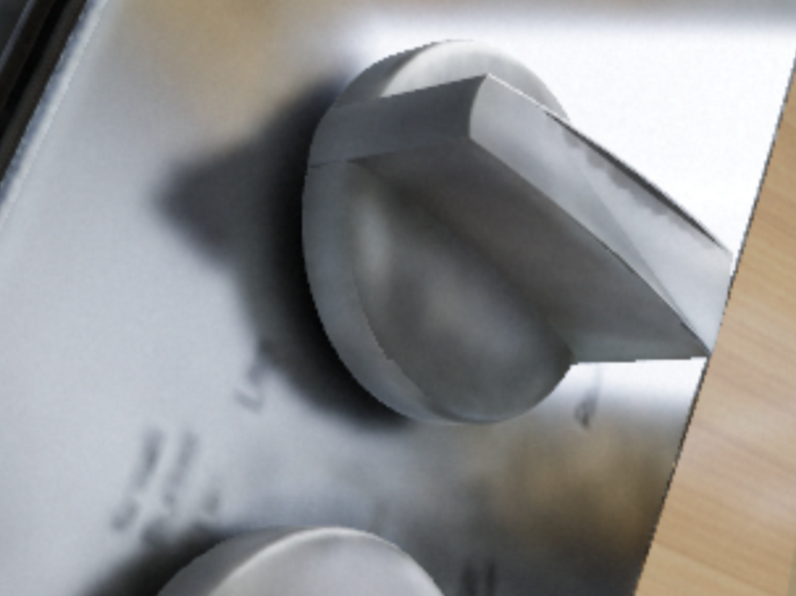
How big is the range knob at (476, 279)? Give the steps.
Real size ~ 4.2 cm
Opposite edges: (373, 395), (598, 142)
Size in pixels = sqrt((598 - 373)**2 + (395 - 142)**2) = 339 px
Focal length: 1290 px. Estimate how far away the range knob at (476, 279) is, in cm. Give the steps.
Depth = focal length * real size / size in pixels = 1290 * 4.2 / 339 = 16.0 cm
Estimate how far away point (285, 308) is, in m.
0.159
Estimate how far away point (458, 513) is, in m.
0.180
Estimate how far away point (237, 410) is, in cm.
15.2
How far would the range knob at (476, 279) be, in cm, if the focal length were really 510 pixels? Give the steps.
Depth = focal length * real size / size in pixels = 510 * 4.2 / 339 = 6.3 cm
